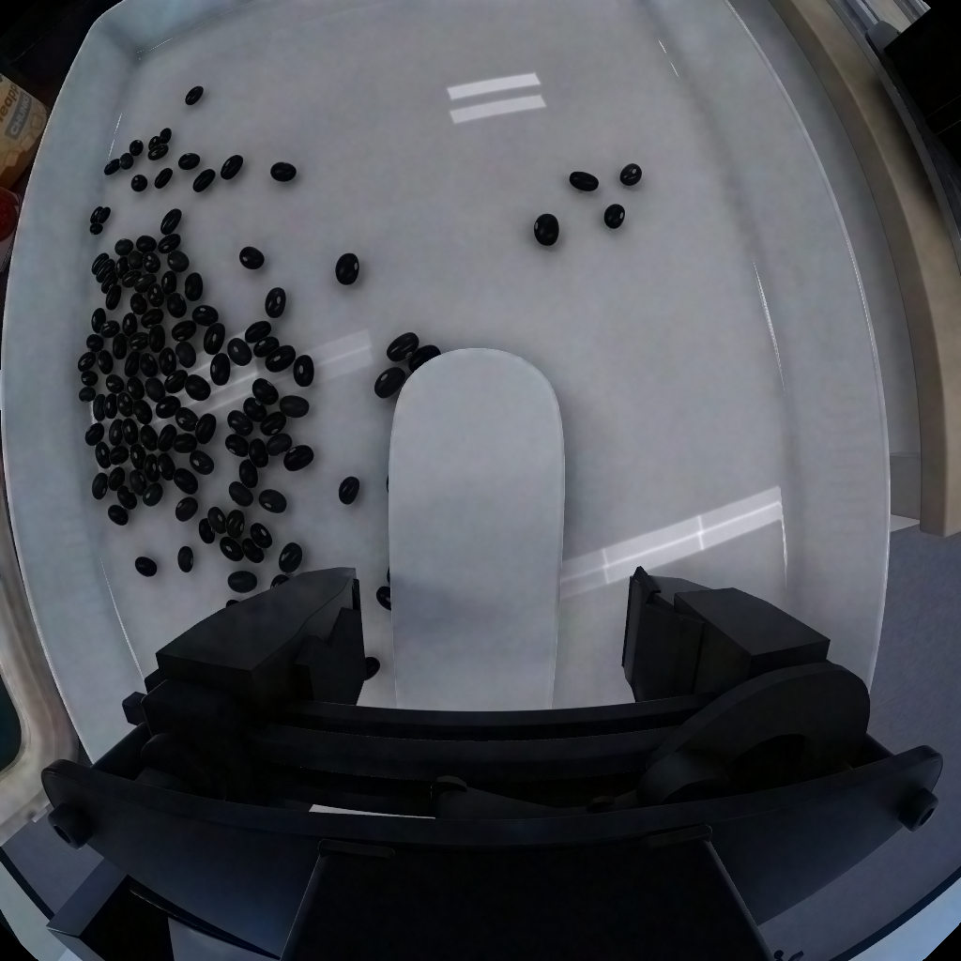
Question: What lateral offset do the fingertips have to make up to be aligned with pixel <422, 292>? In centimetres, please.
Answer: 1.8 centimetres to the left

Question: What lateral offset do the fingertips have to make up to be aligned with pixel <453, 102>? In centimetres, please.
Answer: 1.1 centimetres to the left

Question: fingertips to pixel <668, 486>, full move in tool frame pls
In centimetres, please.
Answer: 4.8 centimetres to the right; 2.5 centimetres up; 3.3 centimetres forward

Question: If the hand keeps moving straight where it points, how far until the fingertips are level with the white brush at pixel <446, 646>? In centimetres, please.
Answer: 0.6 centimetres

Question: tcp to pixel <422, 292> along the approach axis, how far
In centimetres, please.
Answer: 3.3 centimetres

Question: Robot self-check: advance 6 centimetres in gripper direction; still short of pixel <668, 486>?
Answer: Nope

